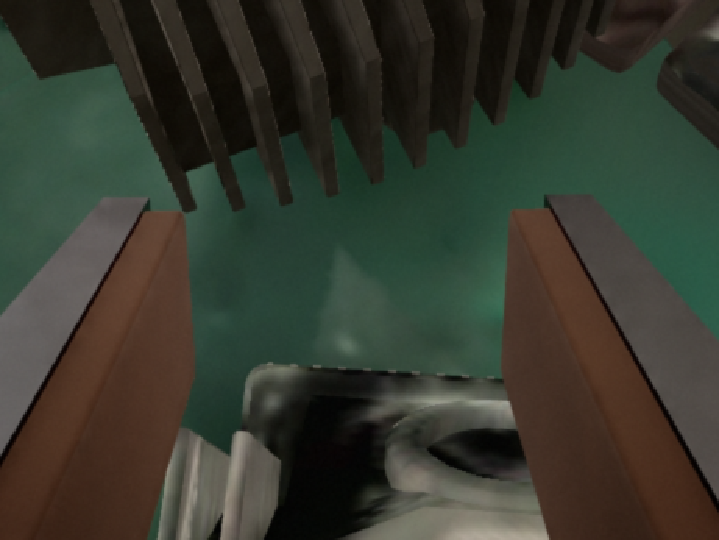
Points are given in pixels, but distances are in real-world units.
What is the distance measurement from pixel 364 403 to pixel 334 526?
0.122ft

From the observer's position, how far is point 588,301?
0.208 feet

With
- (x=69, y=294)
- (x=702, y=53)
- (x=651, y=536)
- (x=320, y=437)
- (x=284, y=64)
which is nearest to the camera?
(x=651, y=536)

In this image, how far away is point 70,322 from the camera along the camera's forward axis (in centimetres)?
6.0

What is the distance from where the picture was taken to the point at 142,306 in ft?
0.210

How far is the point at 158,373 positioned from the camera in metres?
0.069

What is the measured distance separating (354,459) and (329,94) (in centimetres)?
7.7

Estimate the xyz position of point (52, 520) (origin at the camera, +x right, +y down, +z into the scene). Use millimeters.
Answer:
(-14, 11, 45)

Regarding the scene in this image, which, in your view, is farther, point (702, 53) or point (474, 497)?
point (702, 53)

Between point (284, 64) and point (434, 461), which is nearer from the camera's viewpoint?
point (434, 461)

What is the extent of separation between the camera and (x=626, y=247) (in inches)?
2.79

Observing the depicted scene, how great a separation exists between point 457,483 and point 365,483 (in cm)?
1.7

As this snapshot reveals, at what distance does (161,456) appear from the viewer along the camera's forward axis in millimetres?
70

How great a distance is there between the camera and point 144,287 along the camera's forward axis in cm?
6.6

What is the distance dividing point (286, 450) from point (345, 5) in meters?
0.078

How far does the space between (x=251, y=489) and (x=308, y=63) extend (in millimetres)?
70

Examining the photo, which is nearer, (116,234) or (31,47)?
(116,234)

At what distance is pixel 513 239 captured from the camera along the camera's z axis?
0.079 m

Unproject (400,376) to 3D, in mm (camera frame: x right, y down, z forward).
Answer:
(7, 19, 184)

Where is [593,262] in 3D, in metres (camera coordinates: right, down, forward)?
(0.016, 0.000, 0.068)

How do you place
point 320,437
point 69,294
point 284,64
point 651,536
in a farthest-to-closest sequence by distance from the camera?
point 284,64, point 320,437, point 69,294, point 651,536

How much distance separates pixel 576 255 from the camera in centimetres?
7.0
